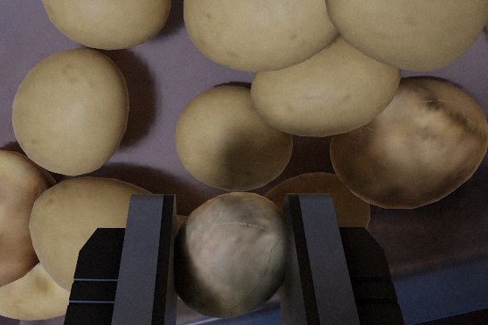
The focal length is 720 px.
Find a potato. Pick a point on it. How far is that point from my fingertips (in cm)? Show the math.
Where the fingertips would meet: at (229, 266), depth ≈ 11.4 cm
Potato: at (244, 250), depth ≈ 10.5 cm
Ahead = object depth − fingertip depth = 10.5 − 11.4 = -0.9 cm
Right of the fingertips ≈ 0.2 cm
Down from the fingertips ≈ -0.3 cm
Distance = √(ahead² + right² + down²) = √((-0.9)² + 0.2² + (-0.3)²) = 1.0 cm
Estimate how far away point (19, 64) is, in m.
0.20
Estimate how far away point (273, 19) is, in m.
0.16
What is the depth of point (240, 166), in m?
0.19
